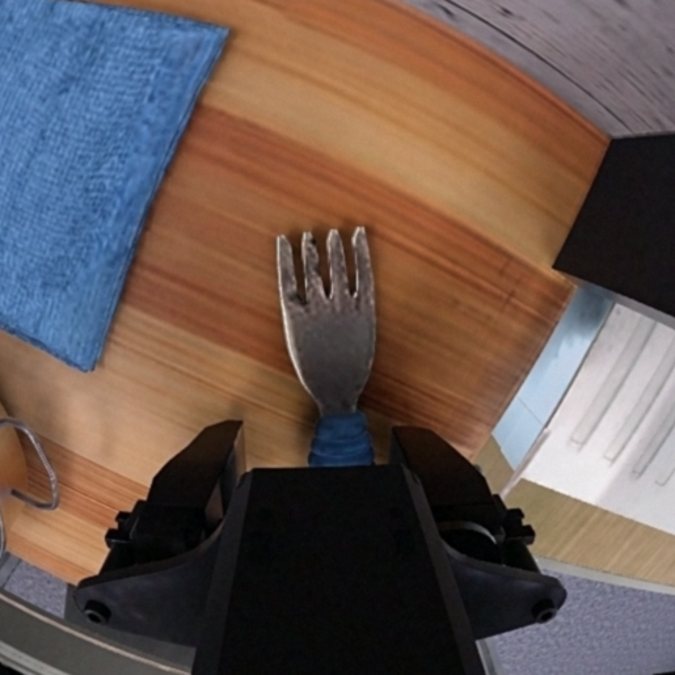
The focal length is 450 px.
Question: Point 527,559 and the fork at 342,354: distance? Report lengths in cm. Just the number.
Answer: 7.2

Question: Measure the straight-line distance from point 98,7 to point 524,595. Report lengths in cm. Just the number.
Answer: 17.5

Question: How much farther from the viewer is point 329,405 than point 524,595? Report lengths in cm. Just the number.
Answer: 5.4

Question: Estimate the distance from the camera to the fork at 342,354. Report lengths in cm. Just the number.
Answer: 12.4

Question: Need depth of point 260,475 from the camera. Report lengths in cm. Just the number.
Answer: 6.1

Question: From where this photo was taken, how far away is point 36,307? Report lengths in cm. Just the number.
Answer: 11.2

